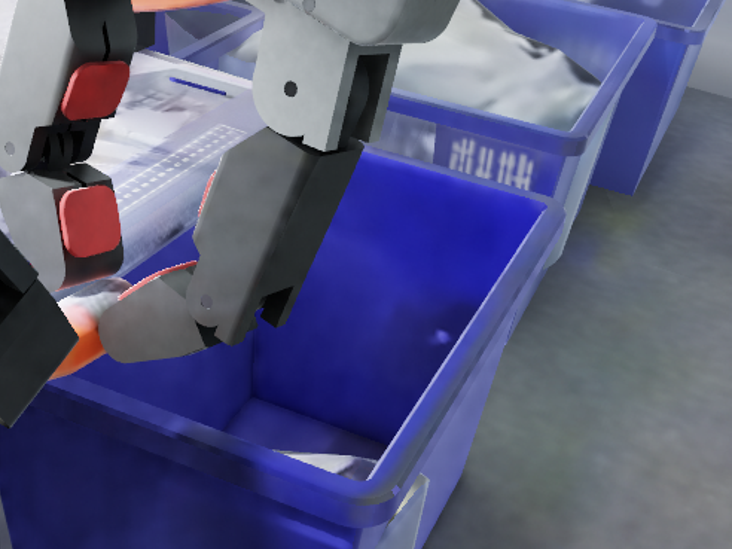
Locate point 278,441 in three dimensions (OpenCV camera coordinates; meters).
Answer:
(-0.132, 0.252, 1.696)

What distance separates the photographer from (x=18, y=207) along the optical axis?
1.624 feet

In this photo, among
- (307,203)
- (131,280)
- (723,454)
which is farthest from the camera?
(723,454)

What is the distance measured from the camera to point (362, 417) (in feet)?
5.627

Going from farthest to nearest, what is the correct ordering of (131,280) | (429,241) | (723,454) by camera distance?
(723,454), (429,241), (131,280)

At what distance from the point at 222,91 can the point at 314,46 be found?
1.705 feet

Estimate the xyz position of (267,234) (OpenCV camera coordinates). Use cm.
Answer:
(-3.8, -1.5, 42.9)

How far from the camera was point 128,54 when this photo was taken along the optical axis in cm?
49.0

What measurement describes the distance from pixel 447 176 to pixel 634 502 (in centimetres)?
58.3

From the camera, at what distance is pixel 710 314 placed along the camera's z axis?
218.5cm

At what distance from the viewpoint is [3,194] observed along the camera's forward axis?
1.634ft

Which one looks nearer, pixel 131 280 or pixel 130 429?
pixel 130 429

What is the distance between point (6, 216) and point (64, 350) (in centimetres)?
14.1

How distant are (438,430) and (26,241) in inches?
24.59

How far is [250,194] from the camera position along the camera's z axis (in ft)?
1.408

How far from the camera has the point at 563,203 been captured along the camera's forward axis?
2.033 m

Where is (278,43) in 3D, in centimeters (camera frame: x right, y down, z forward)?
(-3.2, -8.4, 41.0)

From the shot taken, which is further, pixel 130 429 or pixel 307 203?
pixel 130 429

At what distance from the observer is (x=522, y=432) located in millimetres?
1799

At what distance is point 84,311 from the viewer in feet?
1.601

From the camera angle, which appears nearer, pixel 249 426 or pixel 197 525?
pixel 197 525

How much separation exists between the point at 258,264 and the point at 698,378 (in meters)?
1.689

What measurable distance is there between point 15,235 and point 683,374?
5.488 feet
